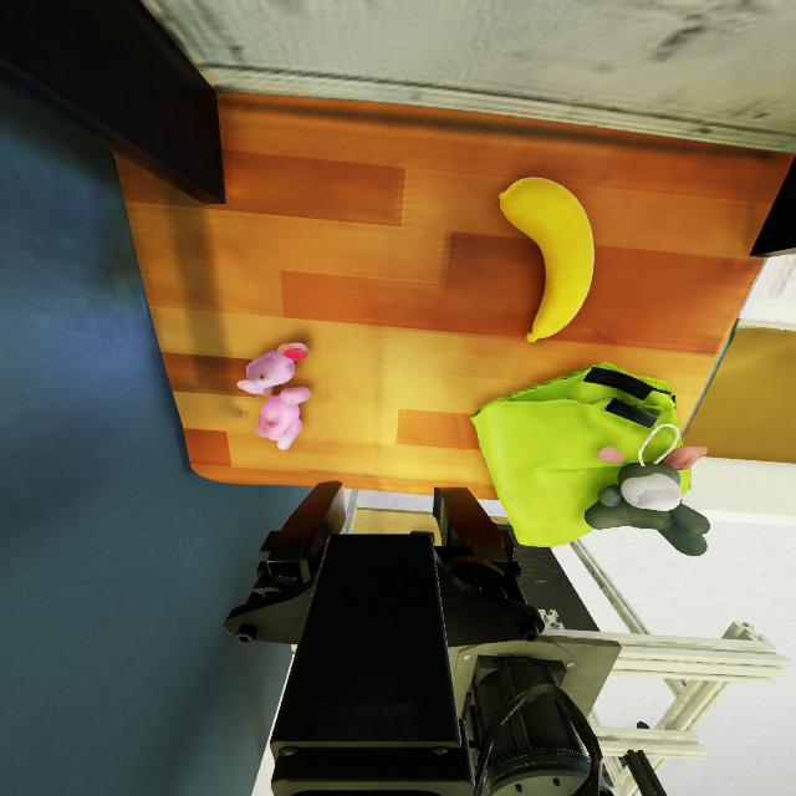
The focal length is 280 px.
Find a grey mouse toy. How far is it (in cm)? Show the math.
Pixel: (654, 486)
Endpoints: (646, 528), (675, 426)
Size in pixels = √((675 - 646)² + (528 - 426)²) = 106 px
Actual size ≈ 7.4 cm
Distance from the camera = focal length × actual size / size in pixels = 280 × 7.4 / 106 = 19.5 cm
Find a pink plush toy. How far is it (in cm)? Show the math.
Pixel: (282, 416)
Endpoints: (273, 440), (292, 388)
Size in pixels = √((292 - 273)² + (440 - 388)²) = 55 px
Actual size ≈ 3.9 cm
Distance from the camera = focal length × actual size / size in pixels = 280 × 3.9 / 55 = 19.9 cm
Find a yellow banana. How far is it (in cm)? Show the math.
Pixel: (562, 239)
Endpoints: (537, 177), (566, 324)
Size in pixels = √((566 - 537)² + (324 - 177)²) = 150 px
Actual size ≈ 7.8 cm
Distance from the camera = focal length × actual size / size in pixels = 280 × 7.8 / 150 = 14.6 cm
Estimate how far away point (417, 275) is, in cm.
17.5
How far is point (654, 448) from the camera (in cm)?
20.5
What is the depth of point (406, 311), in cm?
18.3
